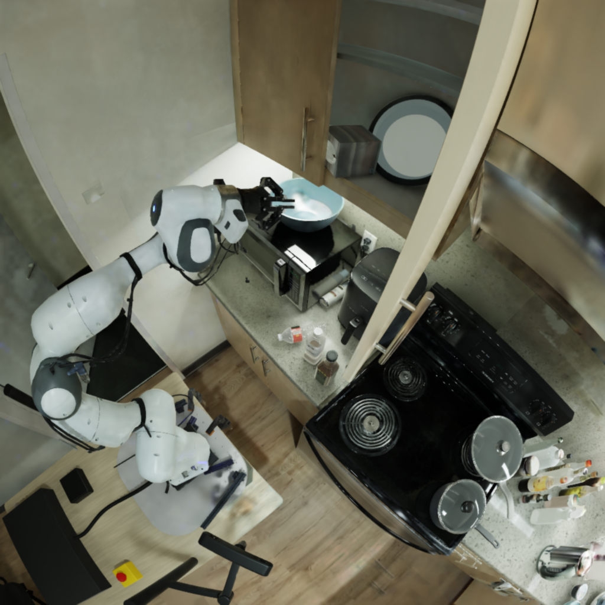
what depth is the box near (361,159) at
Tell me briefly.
Close to 743mm.
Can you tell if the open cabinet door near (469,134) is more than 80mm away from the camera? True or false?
True
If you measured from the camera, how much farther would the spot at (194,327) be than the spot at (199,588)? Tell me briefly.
About 1179mm.
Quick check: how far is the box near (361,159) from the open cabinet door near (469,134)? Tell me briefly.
I get 663mm.
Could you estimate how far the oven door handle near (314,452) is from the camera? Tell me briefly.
It's 980mm away.
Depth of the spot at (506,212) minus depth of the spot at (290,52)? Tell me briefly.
Depth difference is -194mm.
